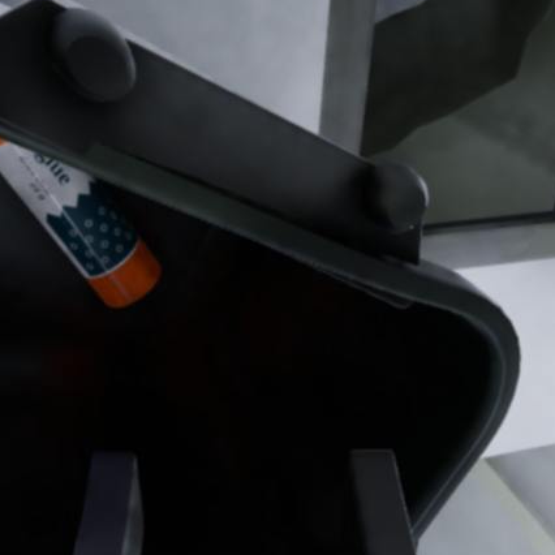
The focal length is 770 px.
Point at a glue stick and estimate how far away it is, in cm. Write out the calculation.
Location: (84, 213)
Endpoints: (49, 234), (105, 189)
Size in pixels = √((105 - 49)² + (234 - 189)²) = 72 px
True size ≈ 2.7 cm
Depth = focal length · true size / size in pixels = 770 · 2.7 / 72 = 28.9 cm
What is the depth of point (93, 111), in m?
0.126
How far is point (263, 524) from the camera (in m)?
0.246
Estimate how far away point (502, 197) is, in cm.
62.5
